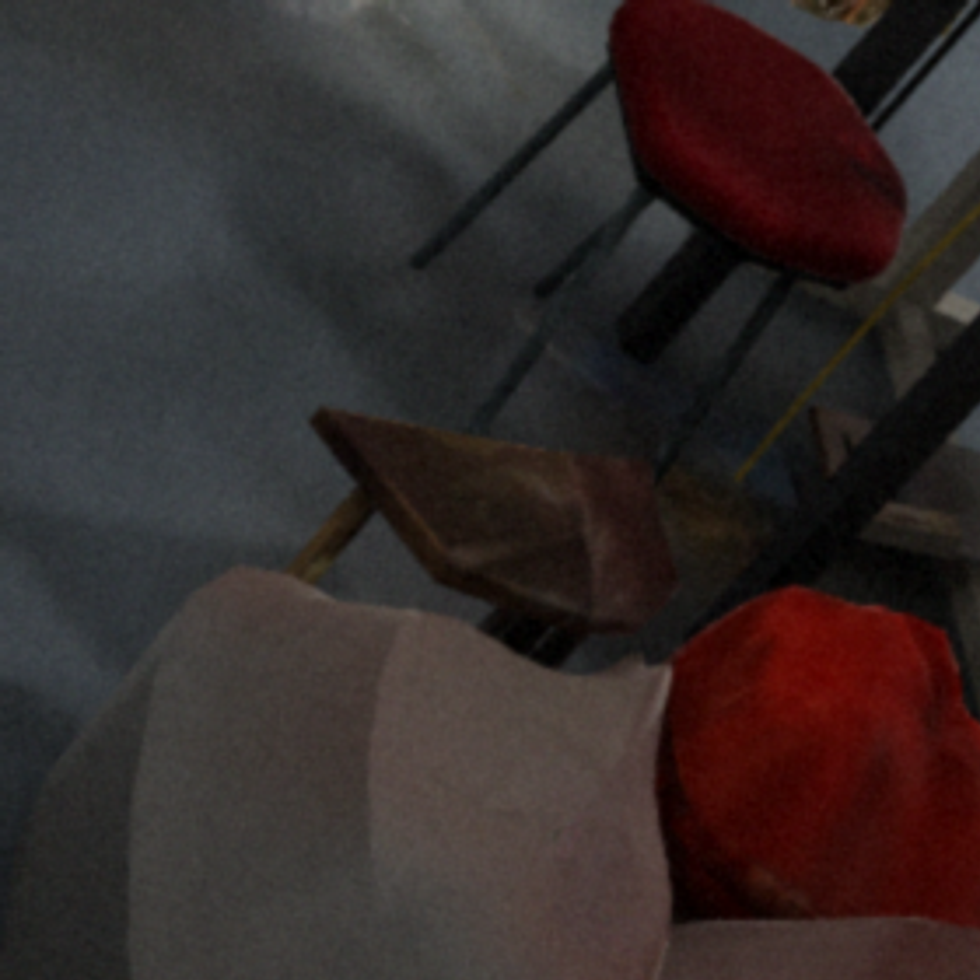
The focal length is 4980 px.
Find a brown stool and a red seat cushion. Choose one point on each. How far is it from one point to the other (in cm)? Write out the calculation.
Brown stool: pixel (603, 547), depth: about 434.9 cm
Red seat cushion: pixel (701, 131), depth: about 471.1 cm
Gap in the image plane: about 39.8 cm
Depth gap = 471.1 - 434.9 = 36.2 cm
Straight-line distance = sqrt(gap in the image plane^2 + depth gap^2) = sqrt(39.8^2 + 36.2^2) = 53.8 cm
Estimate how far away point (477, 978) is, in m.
3.819
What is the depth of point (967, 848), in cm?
438.4
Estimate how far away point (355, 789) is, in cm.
386.0
